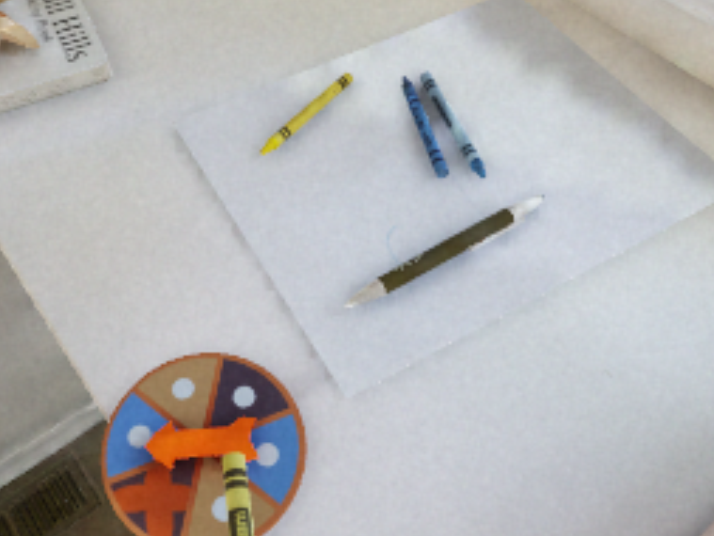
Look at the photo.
is the camera less than 60 centimeters away from the white paper sheet at x=368, y=224
=> yes
Tell me the distance from the viewpoint to the point at x=80, y=455. (Unit: cm)
=> Its depth is about 130.5 centimeters.
Depth of the point at x=190, y=461 from the viewer? (Unit: cm)
=> Around 28.6 centimeters.
How far does the pen at x=512, y=212 lie from the point of view of this shot? (Unit: cm)
=> The depth is 37.3 centimeters.
Is the point at x=122, y=94 nearer the camera than the point at x=433, y=331 is?
=> no
How far is the point at x=520, y=252 from me, looking through this camera? (Unit: cm)
=> The depth is 37.2 centimeters.
